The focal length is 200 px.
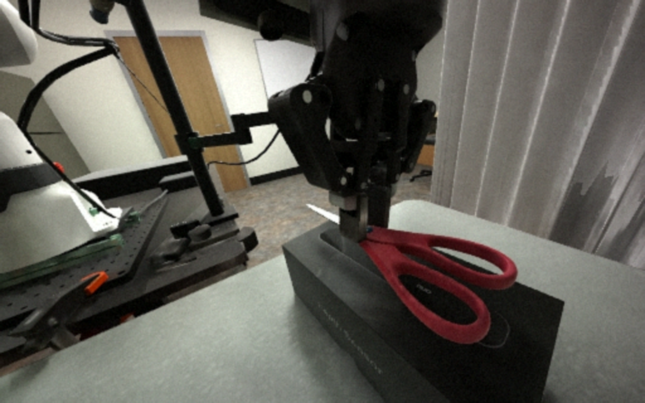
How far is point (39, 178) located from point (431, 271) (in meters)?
0.56

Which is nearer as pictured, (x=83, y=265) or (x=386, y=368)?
(x=386, y=368)

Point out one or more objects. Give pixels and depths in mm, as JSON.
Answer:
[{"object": "red scissors", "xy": [387, 248], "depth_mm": 133}]

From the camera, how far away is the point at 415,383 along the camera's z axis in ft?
0.35

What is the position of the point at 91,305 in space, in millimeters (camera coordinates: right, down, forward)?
(-316, 142, 268)

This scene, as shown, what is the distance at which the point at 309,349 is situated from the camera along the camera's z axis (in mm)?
188

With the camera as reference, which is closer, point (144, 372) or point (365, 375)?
point (365, 375)

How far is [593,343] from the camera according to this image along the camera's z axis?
6.38 inches

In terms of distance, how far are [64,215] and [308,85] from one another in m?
0.50

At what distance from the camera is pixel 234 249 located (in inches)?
13.47

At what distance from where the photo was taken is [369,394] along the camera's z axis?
5.99 inches

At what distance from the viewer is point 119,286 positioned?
296 millimetres

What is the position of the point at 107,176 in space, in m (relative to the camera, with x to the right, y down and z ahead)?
(-0.855, -0.098, 0.779)

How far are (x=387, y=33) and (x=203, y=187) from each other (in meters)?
0.44

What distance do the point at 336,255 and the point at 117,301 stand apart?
315 millimetres

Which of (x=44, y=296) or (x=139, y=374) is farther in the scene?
(x=44, y=296)

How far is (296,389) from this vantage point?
0.16m

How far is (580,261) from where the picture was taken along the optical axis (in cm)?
23.5
